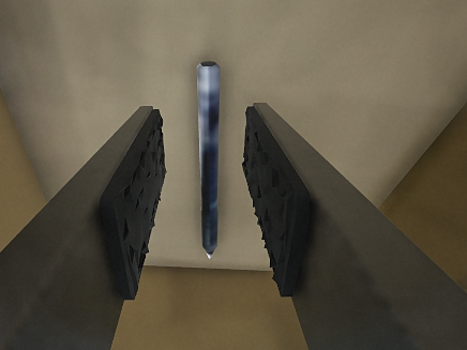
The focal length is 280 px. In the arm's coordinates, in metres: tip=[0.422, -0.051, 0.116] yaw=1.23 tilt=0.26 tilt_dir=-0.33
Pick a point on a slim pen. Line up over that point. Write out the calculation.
Slim pen: pixel (210, 227)
Where the gripper would land: (202, 86)
Gap right in the image: about 0.003 m
Gap up in the image: about -0.095 m
Image right, in the arm's axes = (cos(yaw), sin(yaw)) = (cos(1.23), sin(1.23)) = (0.334, 0.942)
Image up, in the arm's axes = (-sin(yaw), cos(yaw)) = (-0.942, 0.334)
Move = gap right * image right + gap up * image up = 0.003 * (0.334, 0.942) + (-0.095) * (-0.942, 0.334) = (0.090, -0.029) m
New position = tip + move = (0.422, -0.051) + (0.090, -0.029) = (0.512, -0.080) m
Distance to move = sqrt(0.090^2 + (-0.029)^2) = 0.095 m
Lined up already (within 0.02 m)? 0.095 >= 0.02, so no
